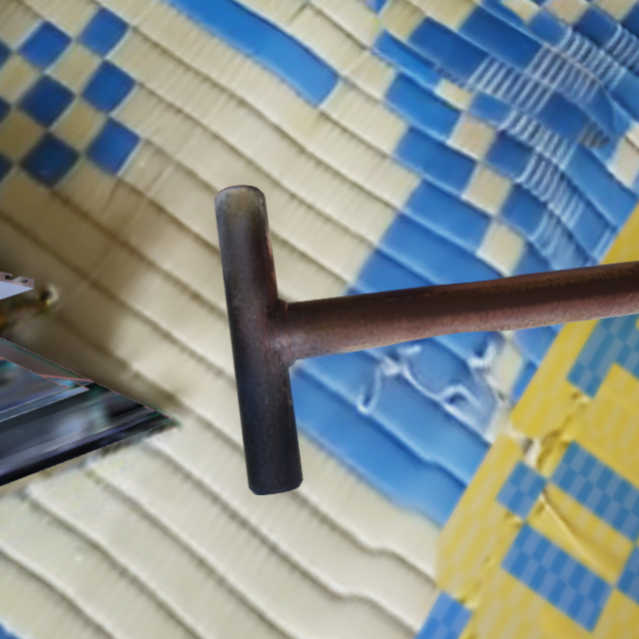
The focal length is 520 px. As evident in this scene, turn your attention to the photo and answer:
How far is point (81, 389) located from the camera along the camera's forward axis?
16.0 centimetres

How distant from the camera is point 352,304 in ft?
0.625

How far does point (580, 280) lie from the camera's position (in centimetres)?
20.2

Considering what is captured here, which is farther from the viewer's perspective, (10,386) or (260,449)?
(260,449)

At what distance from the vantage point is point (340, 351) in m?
0.193

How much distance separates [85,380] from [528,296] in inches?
6.46

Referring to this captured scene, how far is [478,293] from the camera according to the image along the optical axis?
196 millimetres

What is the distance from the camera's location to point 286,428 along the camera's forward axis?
18.2cm

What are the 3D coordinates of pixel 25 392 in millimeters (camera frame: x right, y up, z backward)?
(-81, -20, -144)

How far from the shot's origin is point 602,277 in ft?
0.666

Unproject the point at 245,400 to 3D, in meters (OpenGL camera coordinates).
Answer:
(-0.026, -0.029, -0.183)

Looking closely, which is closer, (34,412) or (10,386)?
(10,386)

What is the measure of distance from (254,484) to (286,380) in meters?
0.037

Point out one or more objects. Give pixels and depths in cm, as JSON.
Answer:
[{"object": "brown hammer", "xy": [263, 326], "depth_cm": 18.5}]

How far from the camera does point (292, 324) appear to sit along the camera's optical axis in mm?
185

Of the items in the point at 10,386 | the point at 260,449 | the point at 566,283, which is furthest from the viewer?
the point at 566,283

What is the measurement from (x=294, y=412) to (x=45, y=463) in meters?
0.087

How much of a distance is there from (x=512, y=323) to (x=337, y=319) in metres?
0.069
